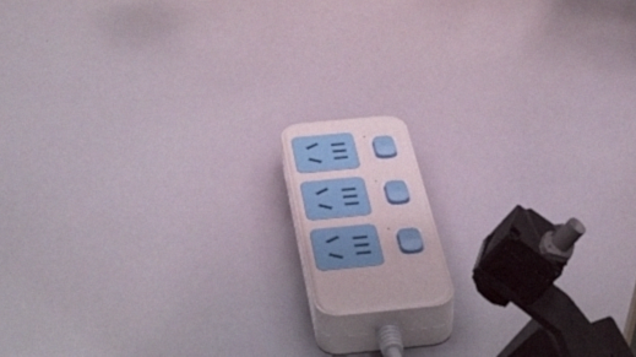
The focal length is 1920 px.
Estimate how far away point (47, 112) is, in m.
1.134
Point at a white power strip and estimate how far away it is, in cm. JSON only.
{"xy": [354, 195], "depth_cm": 101.3}
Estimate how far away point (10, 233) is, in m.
1.037
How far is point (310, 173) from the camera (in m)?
1.030
